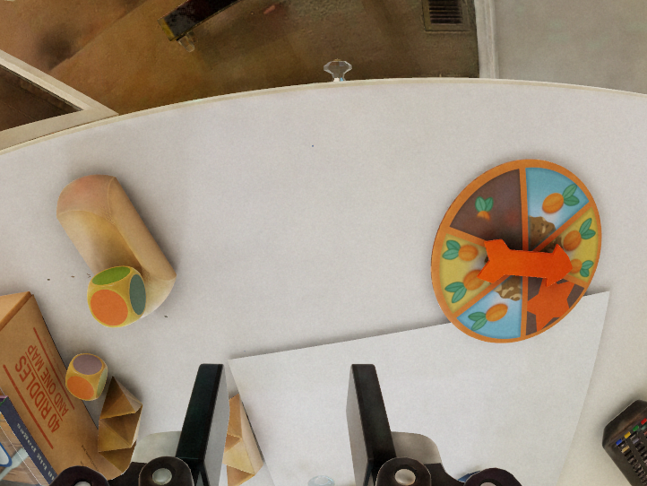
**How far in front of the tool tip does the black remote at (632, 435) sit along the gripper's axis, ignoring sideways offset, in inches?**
2.0 in or so.

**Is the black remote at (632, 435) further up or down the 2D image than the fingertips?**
In the 2D image, the black remote at (632, 435) appears further down.

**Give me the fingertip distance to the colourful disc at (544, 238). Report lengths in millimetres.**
Distance is 145 mm.

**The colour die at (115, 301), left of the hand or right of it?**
The colour die at (115, 301)? left.

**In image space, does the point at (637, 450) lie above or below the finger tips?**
In the picture, the point at (637, 450) is below the finger tips.

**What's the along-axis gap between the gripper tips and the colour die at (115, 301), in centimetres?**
Approximately 3.6 cm.

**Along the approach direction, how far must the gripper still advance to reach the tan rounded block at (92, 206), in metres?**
Roughly 0.058 m ahead of the tips.

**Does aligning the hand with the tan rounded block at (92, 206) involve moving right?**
No.

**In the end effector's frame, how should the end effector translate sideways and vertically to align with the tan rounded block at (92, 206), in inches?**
Shift 3.2 in left and 1.6 in up.

